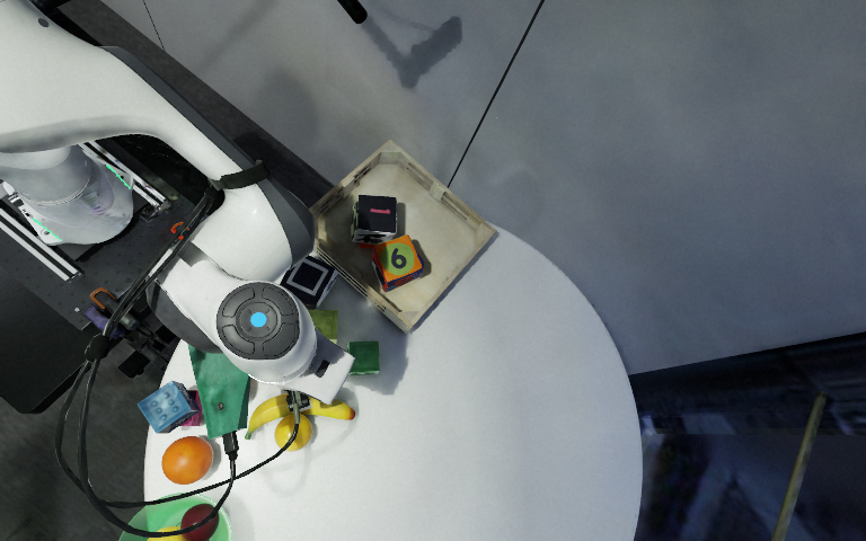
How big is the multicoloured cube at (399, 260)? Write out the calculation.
True size ≈ 9.1 cm
Opposite edges: (375, 271), (418, 253)
Size in pixels = √((418 − 375)² + (271 − 253)²) = 47 px
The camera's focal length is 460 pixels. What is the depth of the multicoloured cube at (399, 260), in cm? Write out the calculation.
Distance from the camera = focal length × true size ÷ size in pixels = 460 × 9.1 ÷ 47 = 89.1 cm
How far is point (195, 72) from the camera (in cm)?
214.7
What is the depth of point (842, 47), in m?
0.675
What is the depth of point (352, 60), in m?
1.382
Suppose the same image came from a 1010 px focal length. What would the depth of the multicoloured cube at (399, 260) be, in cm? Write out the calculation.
Distance from the camera = focal length × true size ÷ size in pixels = 1010 × 9.1 ÷ 47 = 195.6 cm
